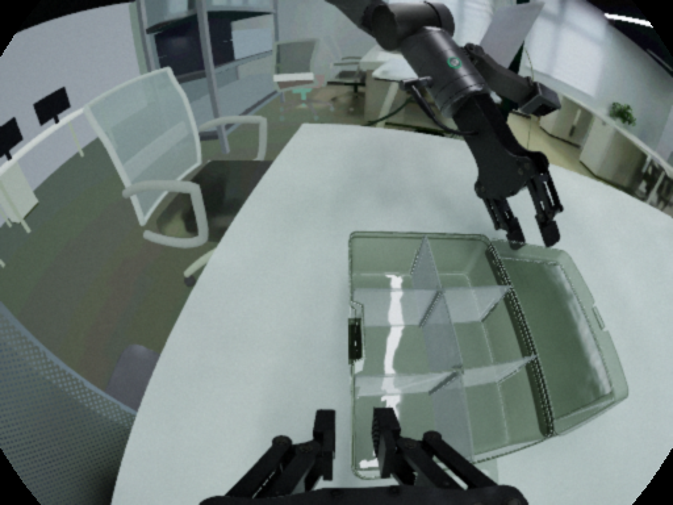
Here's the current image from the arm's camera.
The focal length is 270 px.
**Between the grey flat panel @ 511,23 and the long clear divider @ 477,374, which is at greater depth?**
The grey flat panel

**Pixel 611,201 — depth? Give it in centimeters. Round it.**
35 centimeters

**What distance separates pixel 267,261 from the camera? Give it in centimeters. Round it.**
24 centimeters

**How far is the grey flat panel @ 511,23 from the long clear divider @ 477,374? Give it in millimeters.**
676 millimeters

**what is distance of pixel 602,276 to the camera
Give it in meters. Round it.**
0.22 meters

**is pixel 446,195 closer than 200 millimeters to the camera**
No

